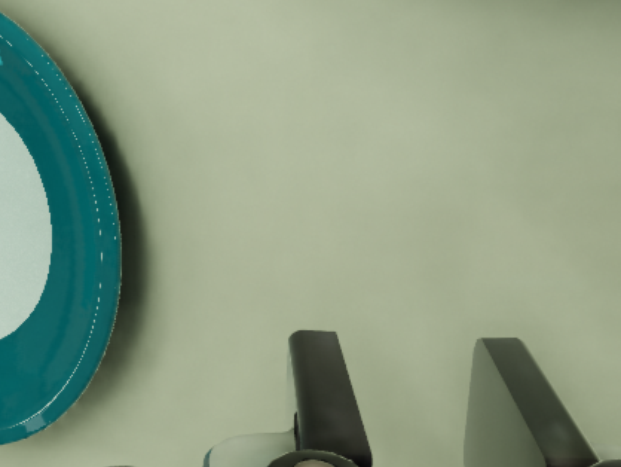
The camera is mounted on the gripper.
Input: From where this photo was taken, how far away is the small teal plate located at x=5, y=253 in centimeters? Just the number.
Output: 24.2
Input: Need depth of the point at x=235, y=417 from the camera. (Unit: centimeters) Just the number.
Output: 23.4
Input: What depth would a depth sensor at the camera report for the point at x=375, y=299 in centimeters? Just the number.
Output: 21.2
Input: Which is farther away in this picture, the point at x=220, y=88 or the point at x=592, y=33?
Output: point at x=220, y=88
